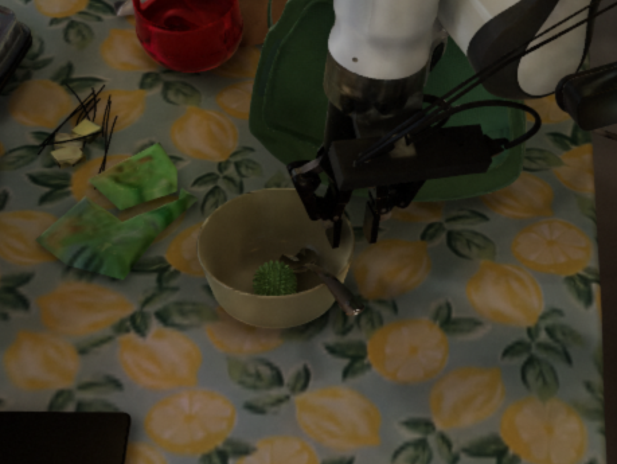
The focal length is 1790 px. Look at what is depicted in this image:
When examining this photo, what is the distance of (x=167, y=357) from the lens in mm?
1646

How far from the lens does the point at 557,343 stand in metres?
1.64

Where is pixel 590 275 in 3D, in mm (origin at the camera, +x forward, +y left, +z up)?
(1713, -271, -41)

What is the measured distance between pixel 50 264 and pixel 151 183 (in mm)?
135

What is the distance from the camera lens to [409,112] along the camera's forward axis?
60.36 inches

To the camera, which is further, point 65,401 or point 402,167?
point 65,401

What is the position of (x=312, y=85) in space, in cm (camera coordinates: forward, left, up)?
(172.8, -0.4, 14.2)

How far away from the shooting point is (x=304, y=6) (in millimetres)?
1689

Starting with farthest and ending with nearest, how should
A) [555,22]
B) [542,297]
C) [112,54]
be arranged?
1. [112,54]
2. [542,297]
3. [555,22]

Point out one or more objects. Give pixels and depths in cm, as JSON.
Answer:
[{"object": "red cup", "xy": [188, 26], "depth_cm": 198.1}, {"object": "green plastic wrapper", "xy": [137, 180], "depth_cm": 179.6}, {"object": "green packet", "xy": [100, 244], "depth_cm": 173.1}]

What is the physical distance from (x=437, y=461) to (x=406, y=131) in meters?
0.31

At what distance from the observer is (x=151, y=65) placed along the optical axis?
195.1 centimetres

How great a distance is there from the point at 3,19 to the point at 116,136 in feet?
0.60

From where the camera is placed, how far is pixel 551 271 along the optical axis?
1.71m

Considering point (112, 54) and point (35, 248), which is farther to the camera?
point (112, 54)

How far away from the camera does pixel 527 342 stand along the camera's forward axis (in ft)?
5.40

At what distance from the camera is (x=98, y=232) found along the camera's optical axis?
1744 mm

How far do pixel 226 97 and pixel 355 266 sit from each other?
0.953 ft
